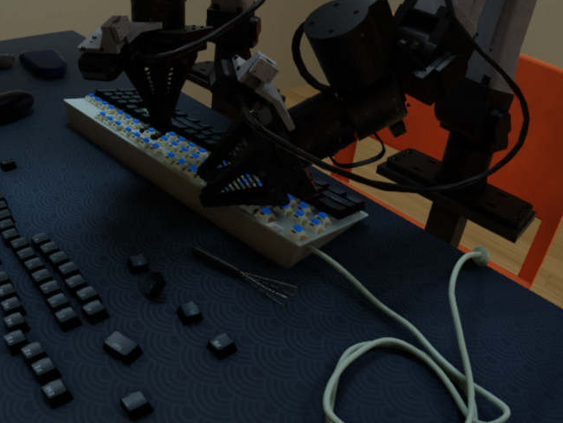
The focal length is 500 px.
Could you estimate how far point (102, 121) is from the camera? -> 0.602 m
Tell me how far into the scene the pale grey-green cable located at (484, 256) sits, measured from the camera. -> 0.473 m
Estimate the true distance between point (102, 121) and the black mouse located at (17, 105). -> 0.167 m
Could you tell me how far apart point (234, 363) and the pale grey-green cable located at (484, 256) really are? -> 0.272 m
